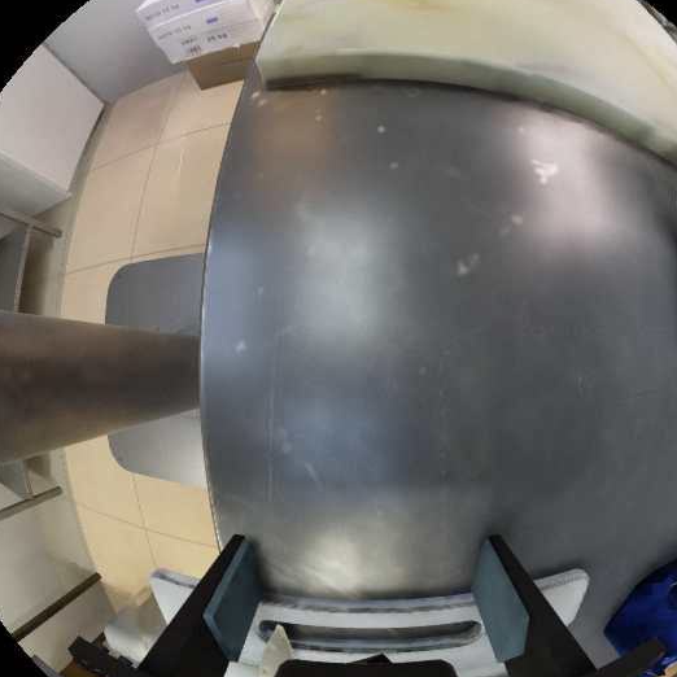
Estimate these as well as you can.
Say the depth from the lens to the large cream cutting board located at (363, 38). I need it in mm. 87 mm
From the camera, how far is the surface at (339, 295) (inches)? 3.9 in
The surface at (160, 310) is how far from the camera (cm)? 65.4 cm
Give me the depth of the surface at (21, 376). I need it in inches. 6.9 in
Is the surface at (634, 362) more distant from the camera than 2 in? Yes
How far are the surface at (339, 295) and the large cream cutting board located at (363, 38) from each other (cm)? 11.3 cm
